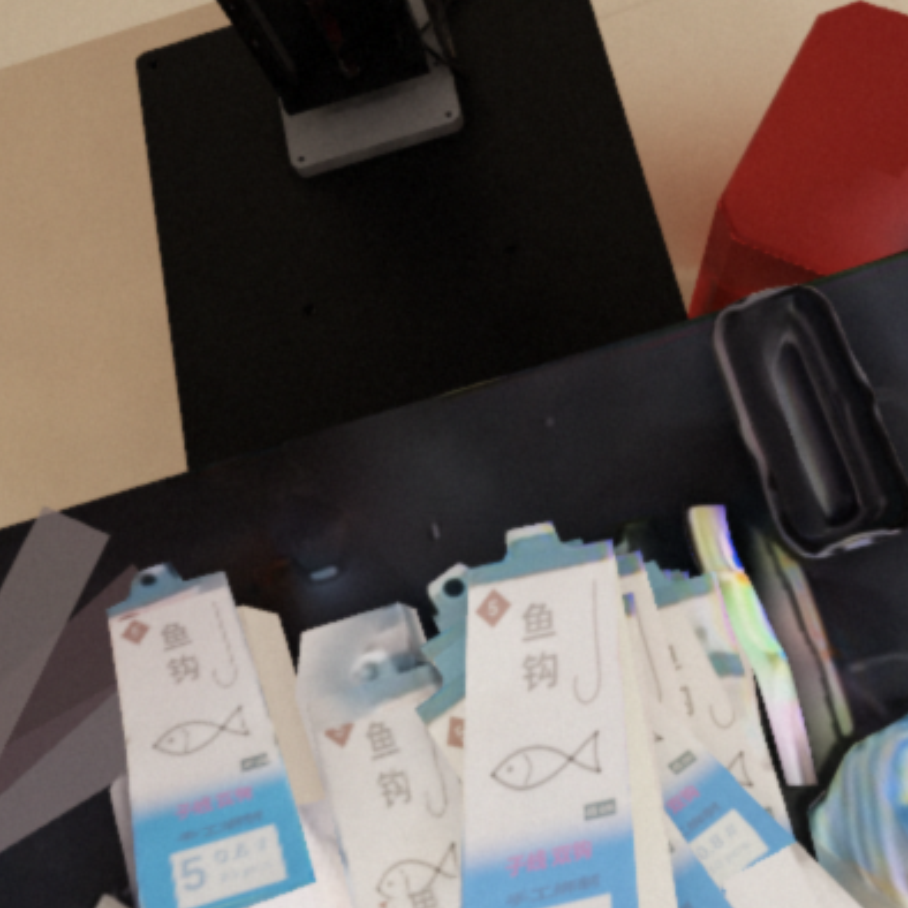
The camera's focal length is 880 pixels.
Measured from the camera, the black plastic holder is 35.1 centimeters away.
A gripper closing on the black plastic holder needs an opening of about 5.5 centimeters.
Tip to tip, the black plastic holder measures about 11.2 centimeters.
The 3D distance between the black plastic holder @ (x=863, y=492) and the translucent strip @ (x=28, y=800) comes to 37.6 centimeters.
